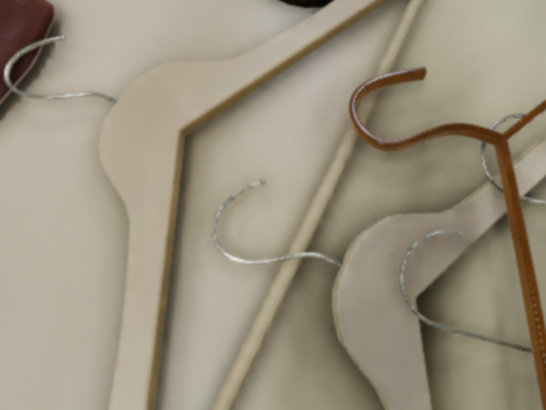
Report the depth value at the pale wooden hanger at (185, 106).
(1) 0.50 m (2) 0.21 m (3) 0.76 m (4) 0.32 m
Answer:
(2) 0.21 m
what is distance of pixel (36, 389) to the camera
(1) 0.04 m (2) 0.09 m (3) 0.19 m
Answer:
(3) 0.19 m
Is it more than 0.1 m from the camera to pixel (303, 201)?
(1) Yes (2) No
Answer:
(1) Yes
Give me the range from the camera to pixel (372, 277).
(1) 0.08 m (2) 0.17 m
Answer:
(2) 0.17 m
